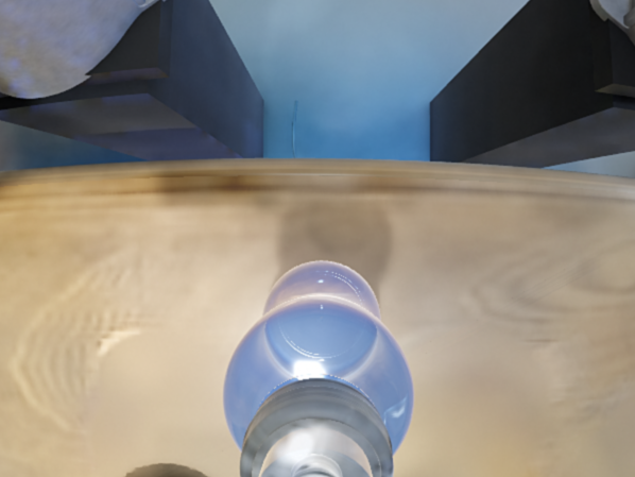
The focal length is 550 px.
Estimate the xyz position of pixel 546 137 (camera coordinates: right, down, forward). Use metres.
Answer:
(0.227, -0.105, 0.515)

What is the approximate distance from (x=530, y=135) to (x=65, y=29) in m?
0.424

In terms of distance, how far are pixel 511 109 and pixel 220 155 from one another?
393mm

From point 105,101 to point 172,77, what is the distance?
64mm

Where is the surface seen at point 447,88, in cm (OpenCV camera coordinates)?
(21.5, -25.3, 88.5)

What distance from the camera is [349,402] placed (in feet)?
0.440

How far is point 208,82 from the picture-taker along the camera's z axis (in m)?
0.543

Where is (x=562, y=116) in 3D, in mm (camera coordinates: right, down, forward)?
(209, -109, 437)

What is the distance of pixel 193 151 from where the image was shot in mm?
696

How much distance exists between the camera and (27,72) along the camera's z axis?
295mm

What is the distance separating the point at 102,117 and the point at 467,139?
516 millimetres

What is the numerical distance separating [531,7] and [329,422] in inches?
19.79

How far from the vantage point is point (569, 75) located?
417 mm

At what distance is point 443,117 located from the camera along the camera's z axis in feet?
3.030

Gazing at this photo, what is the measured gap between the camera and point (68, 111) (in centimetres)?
38.5

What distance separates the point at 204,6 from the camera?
1.666 ft

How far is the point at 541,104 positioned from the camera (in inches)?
19.07
